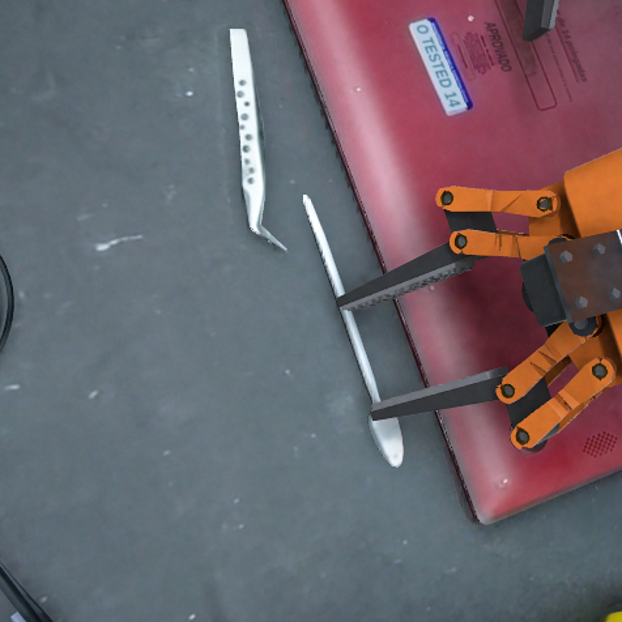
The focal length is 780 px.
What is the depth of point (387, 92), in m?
0.40
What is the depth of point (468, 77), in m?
0.41
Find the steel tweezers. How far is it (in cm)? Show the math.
Location: (248, 110)
Edges: (230, 33), (269, 242)
Size in the image = sqrt((269 - 230)**2 + (242 - 33)**2) = 213 px
Physical size ~ 11.2 cm
Distance from the camera = focal length * physical size / size in the image = 780 * 11.2 / 213 = 41.0 cm
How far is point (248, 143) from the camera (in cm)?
39.3
